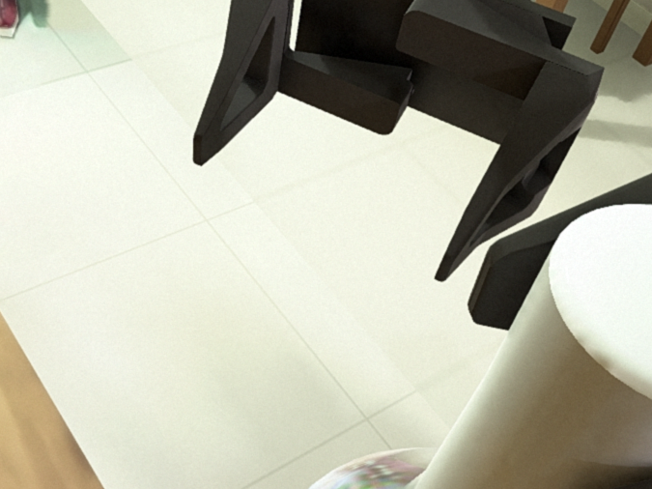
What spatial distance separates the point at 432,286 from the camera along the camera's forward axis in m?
1.82

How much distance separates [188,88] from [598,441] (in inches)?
81.44

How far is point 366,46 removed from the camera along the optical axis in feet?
1.20

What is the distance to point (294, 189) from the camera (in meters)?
1.93

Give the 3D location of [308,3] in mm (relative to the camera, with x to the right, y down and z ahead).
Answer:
(-7, -98, 361)

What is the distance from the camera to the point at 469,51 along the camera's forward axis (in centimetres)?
31.8

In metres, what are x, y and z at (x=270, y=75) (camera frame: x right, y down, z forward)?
(-0.022, -0.067, 0.351)

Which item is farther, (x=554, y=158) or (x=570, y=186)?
(x=570, y=186)

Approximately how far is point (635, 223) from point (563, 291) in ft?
0.05

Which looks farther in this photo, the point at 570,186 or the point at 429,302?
the point at 570,186

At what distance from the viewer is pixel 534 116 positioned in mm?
299

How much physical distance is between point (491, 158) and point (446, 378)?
66.6 cm

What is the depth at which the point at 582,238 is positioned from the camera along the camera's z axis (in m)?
0.10

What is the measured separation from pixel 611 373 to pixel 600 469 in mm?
15

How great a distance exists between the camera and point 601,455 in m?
0.10

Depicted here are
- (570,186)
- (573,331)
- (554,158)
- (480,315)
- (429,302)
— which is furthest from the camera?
(570,186)

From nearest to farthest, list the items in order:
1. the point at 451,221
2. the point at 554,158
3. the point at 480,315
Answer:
the point at 480,315
the point at 554,158
the point at 451,221

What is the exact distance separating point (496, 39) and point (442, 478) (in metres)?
0.21

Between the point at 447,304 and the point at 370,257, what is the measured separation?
185 mm

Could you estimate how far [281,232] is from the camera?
1.84 metres

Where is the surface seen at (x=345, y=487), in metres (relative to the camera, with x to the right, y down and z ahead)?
(0.004, 0.047, 0.172)

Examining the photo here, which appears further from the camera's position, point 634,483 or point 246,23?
point 246,23

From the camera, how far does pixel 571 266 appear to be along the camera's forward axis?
9.9cm
